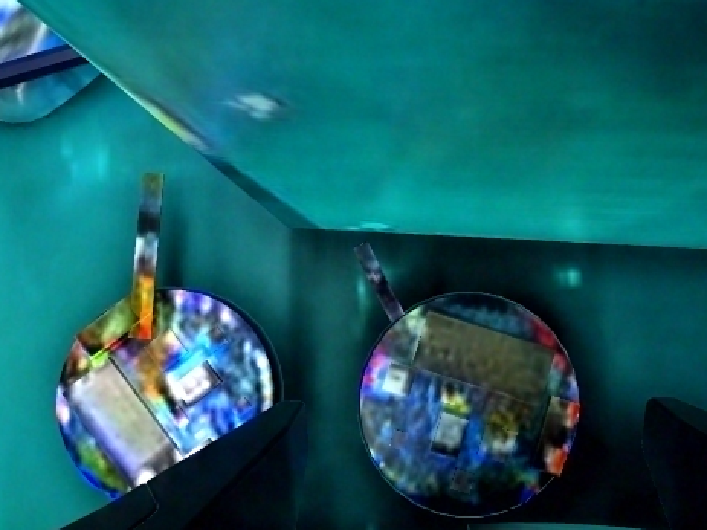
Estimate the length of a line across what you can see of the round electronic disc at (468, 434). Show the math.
Physical size ≈ 4.5 cm
Edge pixels: (465, 291), (471, 517)
Size in pixels = √((471 − 465)² + (517 − 291)²) = 226 px
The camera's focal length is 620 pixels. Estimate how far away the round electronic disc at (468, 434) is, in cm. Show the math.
Distance from the camera = focal length × physical size / size in pixels = 620 × 4.5 / 226 = 12.3 cm
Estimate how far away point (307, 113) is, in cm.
7.0
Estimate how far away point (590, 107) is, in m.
0.06
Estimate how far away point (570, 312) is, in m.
0.14
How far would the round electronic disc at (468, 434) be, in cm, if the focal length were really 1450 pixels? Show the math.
Distance from the camera = focal length × physical size / size in pixels = 1450 × 4.5 / 226 = 28.9 cm
